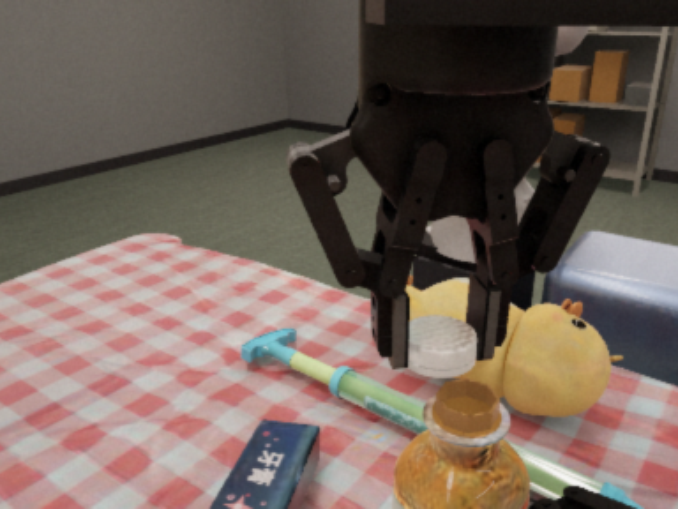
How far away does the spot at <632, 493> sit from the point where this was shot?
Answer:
Close to 462 mm.
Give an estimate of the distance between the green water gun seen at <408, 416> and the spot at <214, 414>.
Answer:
approx 184 mm
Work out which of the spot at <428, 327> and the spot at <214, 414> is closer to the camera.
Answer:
The spot at <428, 327>, I think.
